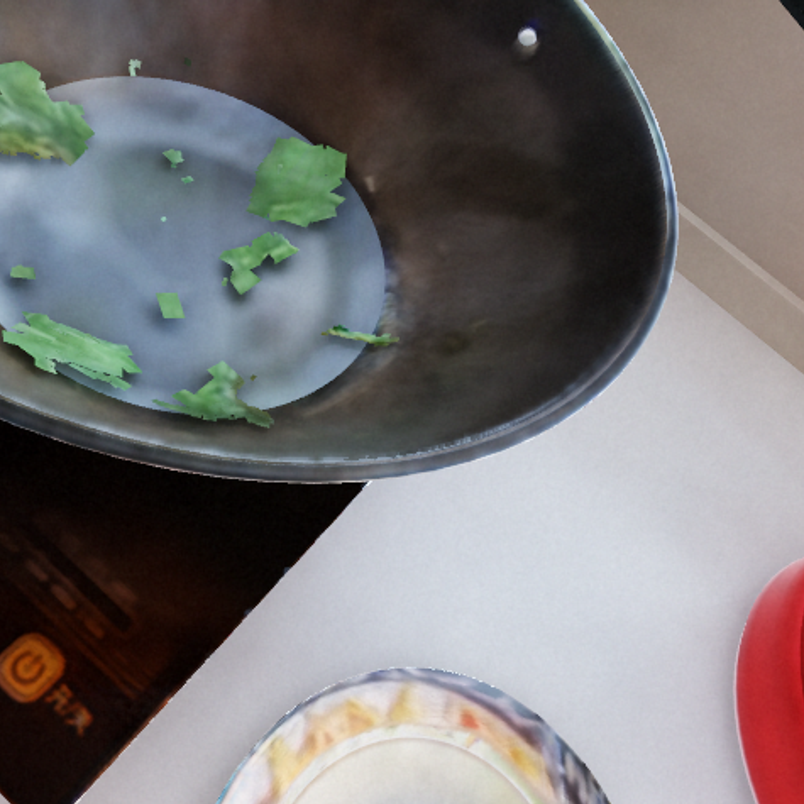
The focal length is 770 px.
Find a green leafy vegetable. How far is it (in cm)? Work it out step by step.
Location: (298, 161)
Edge pixels: (255, 173), (331, 189)
Size in pixels = sqrt((331 - 255)^2 + (189 - 173)^2) = 78 px
Physical size ≈ 4.1 cm
Distance = focal length * physical size / size in pixels = 770 * 4.1 / 78 = 40.5 cm
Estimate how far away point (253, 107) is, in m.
0.420
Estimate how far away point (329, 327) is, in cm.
37.7
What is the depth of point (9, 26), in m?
0.357
